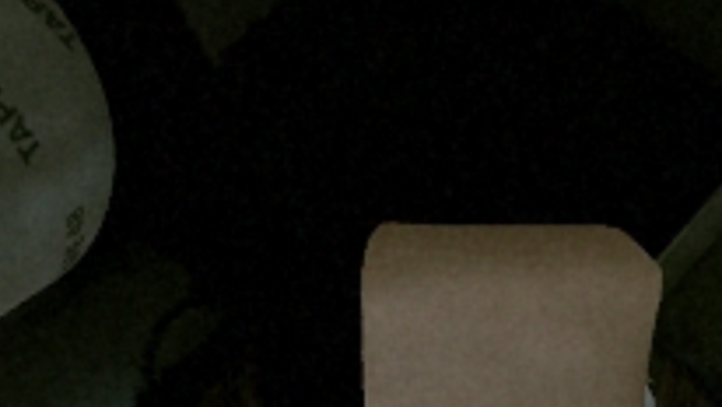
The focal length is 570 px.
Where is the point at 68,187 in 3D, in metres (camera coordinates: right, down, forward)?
(-0.048, -0.003, 0.110)

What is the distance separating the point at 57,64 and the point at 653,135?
106 mm

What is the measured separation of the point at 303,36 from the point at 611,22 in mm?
56

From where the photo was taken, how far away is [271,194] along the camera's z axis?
0.12 meters

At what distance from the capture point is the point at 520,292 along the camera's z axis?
0.09 metres

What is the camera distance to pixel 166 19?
11.3 cm

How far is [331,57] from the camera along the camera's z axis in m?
0.11

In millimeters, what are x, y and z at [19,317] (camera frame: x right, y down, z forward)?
(-71, 24, 140)

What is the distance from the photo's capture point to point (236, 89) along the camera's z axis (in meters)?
0.11

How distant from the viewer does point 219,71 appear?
11.4 centimetres

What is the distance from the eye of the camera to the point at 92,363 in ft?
0.46

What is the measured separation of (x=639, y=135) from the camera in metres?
0.10

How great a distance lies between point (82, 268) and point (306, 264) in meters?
0.05
